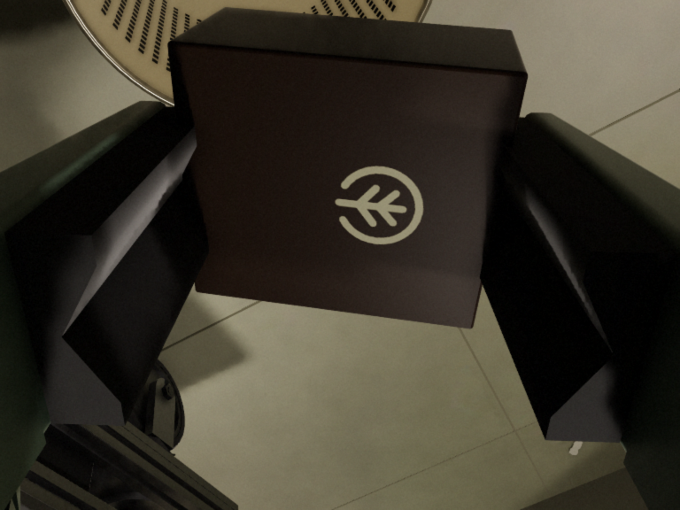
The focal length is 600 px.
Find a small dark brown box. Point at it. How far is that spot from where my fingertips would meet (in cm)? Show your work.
Where the fingertips would meet: at (343, 172), depth ~ 10.1 cm
Small dark brown box: at (316, 123), depth ~ 8.2 cm
Ahead = object depth - fingertip depth = 8.2 - 10.1 = -1.9 cm
Right of the fingertips ~ -0.4 cm
Down from the fingertips ~ -0.4 cm
Distance = sqrt(ahead**2 + right**2 + down**2) = sqrt((-1.9)**2 + (-0.4)**2 + (-0.4)**2) = 2.0 cm
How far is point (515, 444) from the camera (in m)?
1.226
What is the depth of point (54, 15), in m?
0.579
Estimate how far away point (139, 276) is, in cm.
7.2
